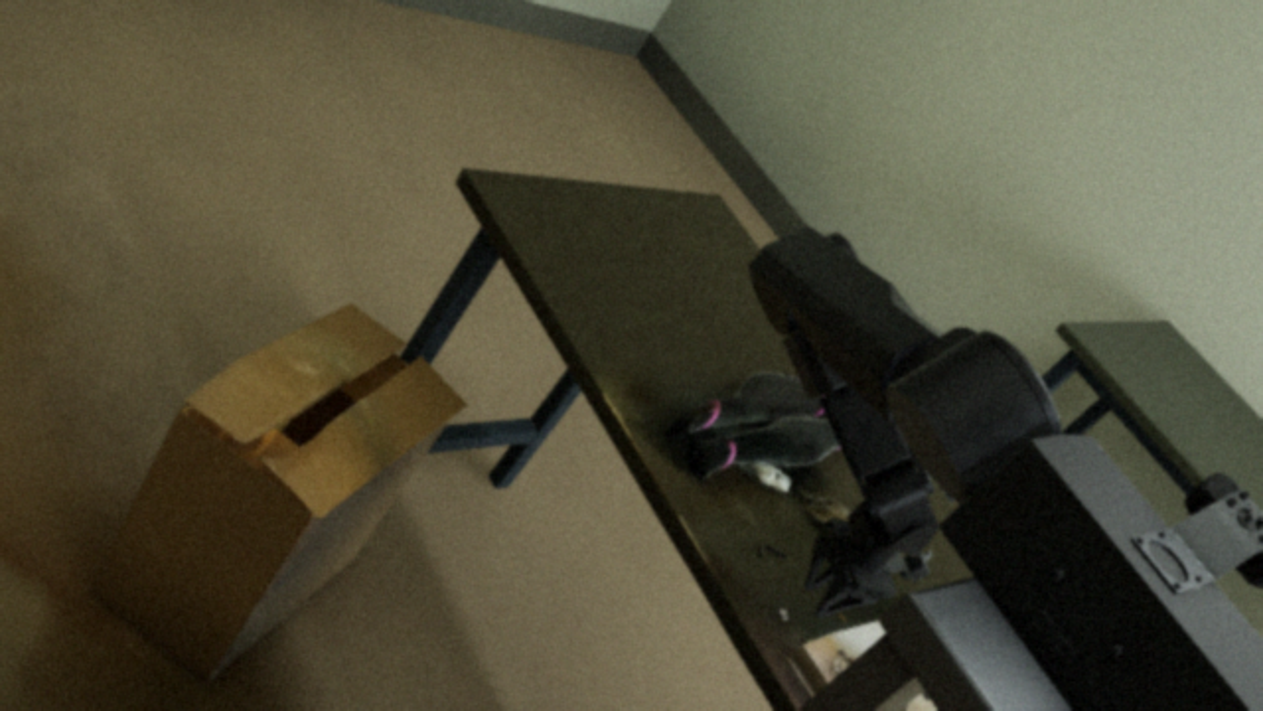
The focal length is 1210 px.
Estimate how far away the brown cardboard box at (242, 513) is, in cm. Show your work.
Actual size ≈ 62.0 cm
Edge pixels: (148, 636), (386, 328)
Size in pixels = √((386 - 148)² + (636 - 328)²) = 389 px
Depth = focal length × actual size / size in pixels = 1210 × 62.0 / 389 = 192.9 cm
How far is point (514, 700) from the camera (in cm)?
227.5
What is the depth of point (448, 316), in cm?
204.3
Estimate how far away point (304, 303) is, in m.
2.733
